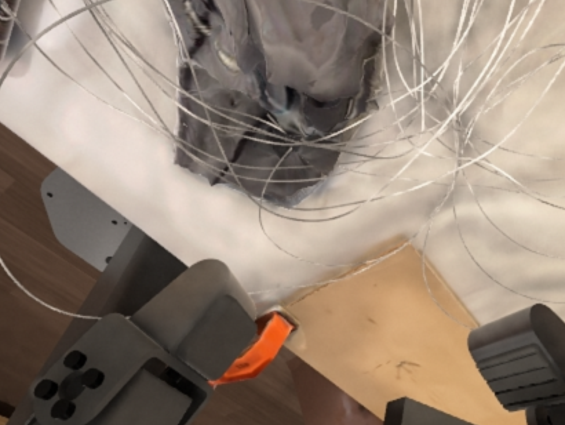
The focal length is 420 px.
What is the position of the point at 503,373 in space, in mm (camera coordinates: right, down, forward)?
(59, 43, 103)

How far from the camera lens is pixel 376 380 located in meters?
0.382

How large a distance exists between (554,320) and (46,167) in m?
1.609

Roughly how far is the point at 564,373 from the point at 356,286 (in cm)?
22.4

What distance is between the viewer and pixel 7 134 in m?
1.416

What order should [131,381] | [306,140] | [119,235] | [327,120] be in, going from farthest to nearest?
[119,235] > [306,140] > [327,120] > [131,381]

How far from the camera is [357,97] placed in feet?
0.694

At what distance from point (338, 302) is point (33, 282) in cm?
179.5

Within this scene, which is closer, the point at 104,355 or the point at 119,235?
the point at 104,355

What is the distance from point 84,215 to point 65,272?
82.2 centimetres

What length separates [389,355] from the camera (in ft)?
1.179

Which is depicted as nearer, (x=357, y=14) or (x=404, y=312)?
(x=357, y=14)

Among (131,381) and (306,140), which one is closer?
(131,381)

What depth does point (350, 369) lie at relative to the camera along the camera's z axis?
0.375m

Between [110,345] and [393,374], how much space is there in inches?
13.36

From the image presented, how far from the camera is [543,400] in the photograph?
3.75 inches

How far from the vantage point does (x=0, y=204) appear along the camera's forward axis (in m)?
1.577

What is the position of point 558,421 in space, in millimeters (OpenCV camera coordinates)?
(75, 56, 100)

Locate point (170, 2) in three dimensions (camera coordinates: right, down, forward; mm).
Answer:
(-52, -100, 215)

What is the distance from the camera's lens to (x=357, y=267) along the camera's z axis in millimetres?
307

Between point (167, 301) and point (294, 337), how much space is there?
0.269 meters

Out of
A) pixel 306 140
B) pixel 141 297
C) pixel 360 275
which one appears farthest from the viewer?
pixel 141 297

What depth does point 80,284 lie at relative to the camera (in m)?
1.774
